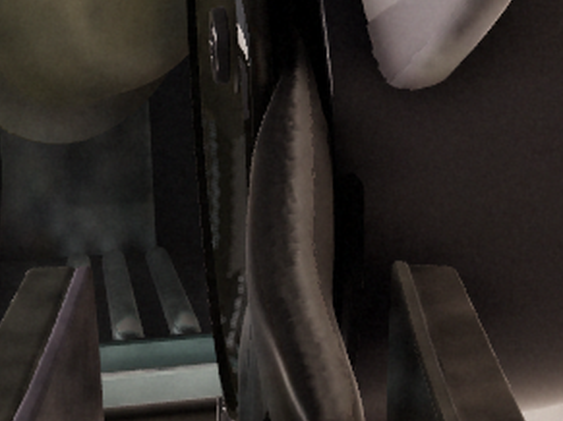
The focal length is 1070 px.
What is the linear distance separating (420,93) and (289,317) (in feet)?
0.201

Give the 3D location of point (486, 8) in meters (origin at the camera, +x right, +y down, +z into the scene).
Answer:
(0.025, -0.025, 0.132)

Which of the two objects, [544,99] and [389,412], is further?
[544,99]

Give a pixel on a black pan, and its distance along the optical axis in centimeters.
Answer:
[273, 404], 9.2 centimeters

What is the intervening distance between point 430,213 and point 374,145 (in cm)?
1.3

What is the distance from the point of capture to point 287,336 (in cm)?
9.1

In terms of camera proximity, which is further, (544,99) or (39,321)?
(544,99)

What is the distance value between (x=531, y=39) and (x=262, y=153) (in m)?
0.046

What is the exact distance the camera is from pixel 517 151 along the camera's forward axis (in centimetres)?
15.0

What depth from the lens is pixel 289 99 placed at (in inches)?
5.45

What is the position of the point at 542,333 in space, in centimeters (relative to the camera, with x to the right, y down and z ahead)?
(4.0, 1.9, 16.4)

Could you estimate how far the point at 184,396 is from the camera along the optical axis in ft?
1.241

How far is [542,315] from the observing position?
0.161 metres

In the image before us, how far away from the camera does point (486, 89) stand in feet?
0.488

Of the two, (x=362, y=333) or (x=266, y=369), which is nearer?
(x=266, y=369)

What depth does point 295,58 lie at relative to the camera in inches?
5.87

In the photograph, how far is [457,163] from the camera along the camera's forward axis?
148mm
